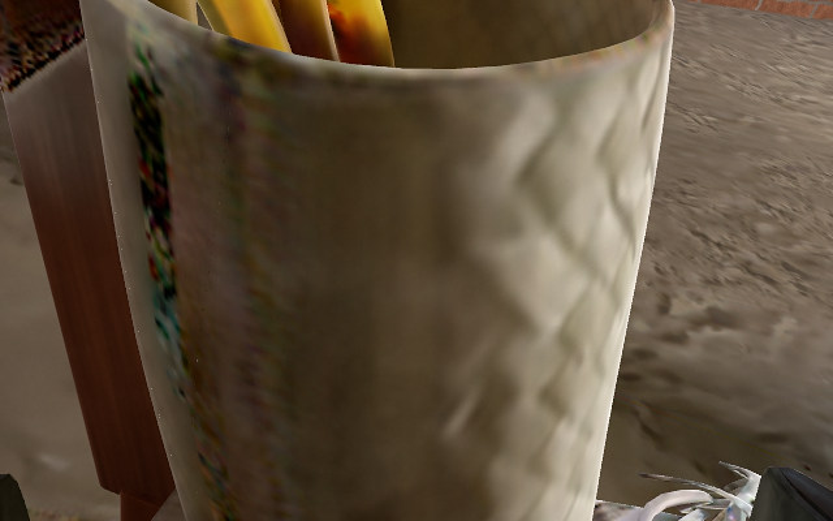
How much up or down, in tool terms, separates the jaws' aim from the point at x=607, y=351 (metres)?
Up by 0.018 metres
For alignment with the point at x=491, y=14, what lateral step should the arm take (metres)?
Right by 0.017 metres
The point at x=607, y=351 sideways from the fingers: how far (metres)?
Right by 0.026 metres
